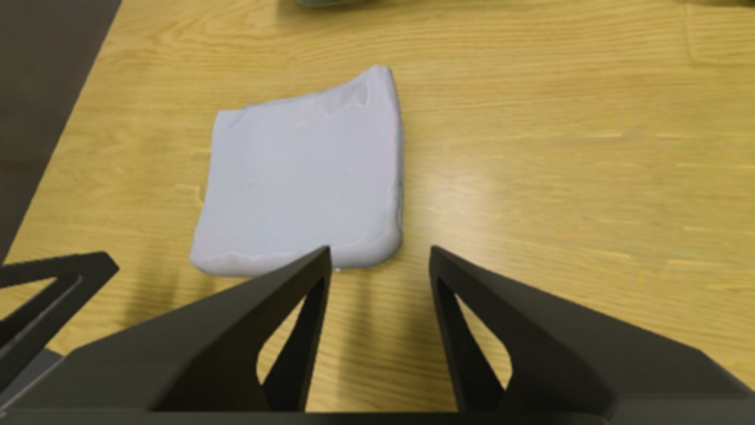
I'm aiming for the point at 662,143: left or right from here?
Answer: Right.
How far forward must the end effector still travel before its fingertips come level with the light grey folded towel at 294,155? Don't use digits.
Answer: Eleven centimetres.
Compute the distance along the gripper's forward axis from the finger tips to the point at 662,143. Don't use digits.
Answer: Eight centimetres.
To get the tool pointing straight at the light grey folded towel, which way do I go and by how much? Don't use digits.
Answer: Left: seven centimetres / up: two centimetres.
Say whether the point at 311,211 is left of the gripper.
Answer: Yes.
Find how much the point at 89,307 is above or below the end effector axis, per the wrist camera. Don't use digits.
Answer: Down: fourteen centimetres.
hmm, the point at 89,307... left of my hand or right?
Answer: Left.
